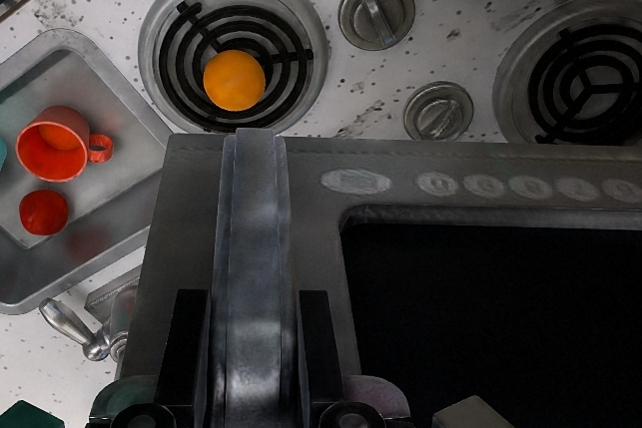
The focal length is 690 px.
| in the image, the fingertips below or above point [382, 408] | above |
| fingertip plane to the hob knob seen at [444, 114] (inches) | 13.7 |
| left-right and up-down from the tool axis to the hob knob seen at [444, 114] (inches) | right: 5.2; down: 3.3 |
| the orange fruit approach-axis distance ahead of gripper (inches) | 12.1 |
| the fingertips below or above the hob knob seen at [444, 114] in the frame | below |
